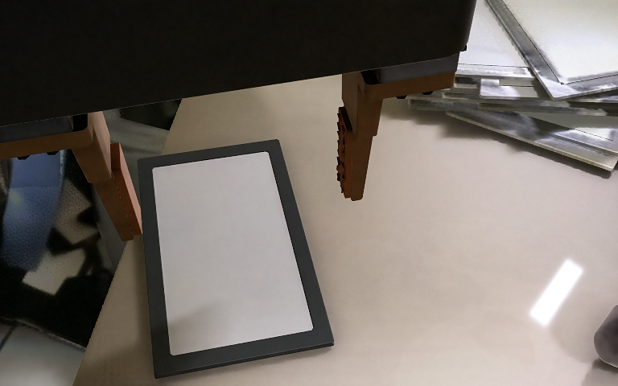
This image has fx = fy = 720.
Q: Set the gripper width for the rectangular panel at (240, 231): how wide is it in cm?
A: 7 cm
